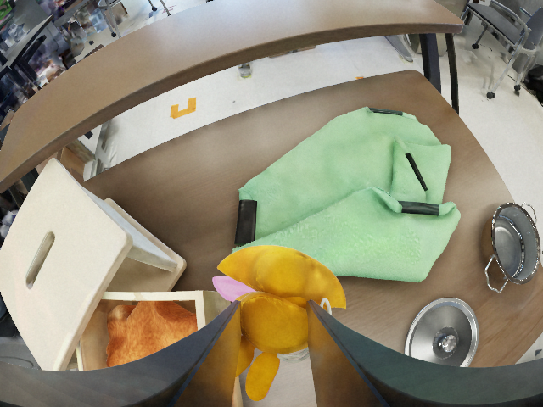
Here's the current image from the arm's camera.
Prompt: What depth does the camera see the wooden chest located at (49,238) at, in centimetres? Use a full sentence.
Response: The estimated depth of the wooden chest located at (49,238) from the camera is 15.7 cm.

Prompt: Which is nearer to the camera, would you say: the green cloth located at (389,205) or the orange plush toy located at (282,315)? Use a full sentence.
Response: Measured from the camera, the closer of the green cloth located at (389,205) and the orange plush toy located at (282,315) is the orange plush toy.

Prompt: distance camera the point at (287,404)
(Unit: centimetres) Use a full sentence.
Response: Relative to the camera, the point at (287,404) sits at a depth of 18.9 cm.

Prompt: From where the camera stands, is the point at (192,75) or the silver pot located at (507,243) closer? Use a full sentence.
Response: Depth-wise, of the point at (192,75) and the silver pot located at (507,243), the nearer is the point at (192,75).

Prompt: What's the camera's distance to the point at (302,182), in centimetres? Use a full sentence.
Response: The point at (302,182) appears at a camera distance of 26.7 cm.

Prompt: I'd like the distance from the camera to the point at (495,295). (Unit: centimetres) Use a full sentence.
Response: The camera sees the point at (495,295) at a depth of 20.1 cm.

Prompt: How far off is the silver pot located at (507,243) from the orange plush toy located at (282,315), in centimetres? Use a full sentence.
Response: The vector from the orange plush toy located at (282,315) to the silver pot located at (507,243) has a length of 31.7 cm.

